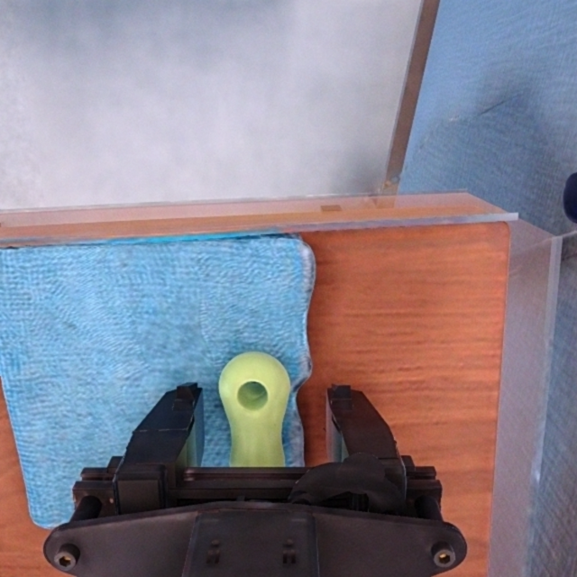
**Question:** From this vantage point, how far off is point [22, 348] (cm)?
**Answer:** About 20.2 centimetres.

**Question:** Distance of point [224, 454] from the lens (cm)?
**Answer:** 21.3 centimetres, roughly.

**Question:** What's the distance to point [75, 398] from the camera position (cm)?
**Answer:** That's 20.7 centimetres.

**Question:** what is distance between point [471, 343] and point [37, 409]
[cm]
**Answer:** I get 15.3 centimetres.

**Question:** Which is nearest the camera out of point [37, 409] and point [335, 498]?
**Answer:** That's point [335, 498].

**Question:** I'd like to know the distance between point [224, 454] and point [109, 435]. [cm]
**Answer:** roughly 4.1 centimetres

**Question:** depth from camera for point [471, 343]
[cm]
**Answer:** That's 21.2 centimetres.

